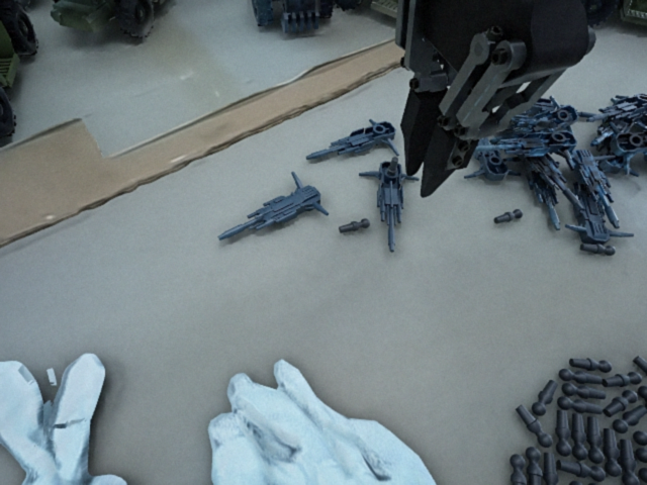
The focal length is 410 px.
The camera sees the spot at (421, 135) at a depth of 24 cm.
The camera's distance to the heaped toy gun seen at (545, 161) comes out to 31 cm.
The camera is separated from the torn tan cardboard seen at (51, 188) by 30 cm.
The distance of the heaped toy gun seen at (545, 161) from the spot at (27, 229) is about 37 cm.
From the camera's viewpoint, the closer of the peg seen at (624, 379) and the spot at (8, 31) is the peg seen at (624, 379).
The depth of the spot at (27, 229) is 28 cm.
